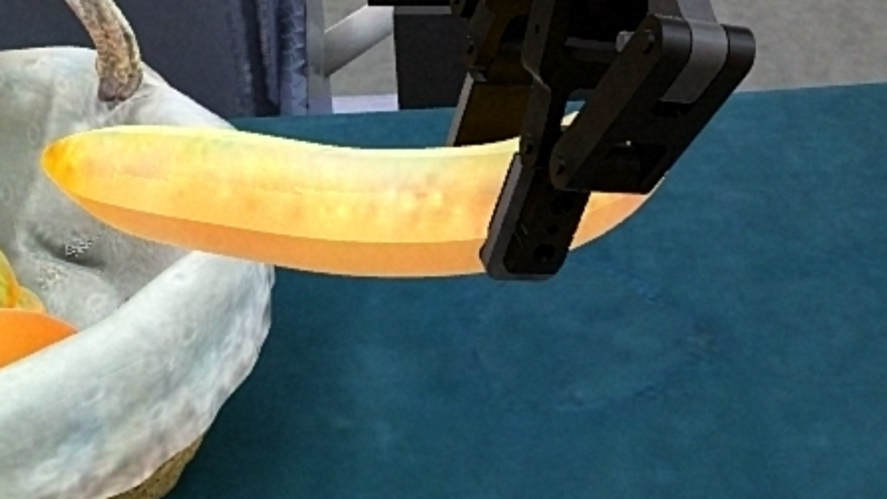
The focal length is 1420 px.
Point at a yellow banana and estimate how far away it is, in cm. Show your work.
Location: (416, 191)
Endpoints: (276, 266), (280, 137)
Span in the image = √((280 − 276)² + (266 − 137)²) = 129 px
Physical span ≈ 3.6 cm
Distance = focal length × physical span ÷ span in the image = 1420 × 3.6 ÷ 129 = 39.6 cm
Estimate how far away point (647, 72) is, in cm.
30.8
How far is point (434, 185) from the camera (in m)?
0.38
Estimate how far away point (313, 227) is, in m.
0.38
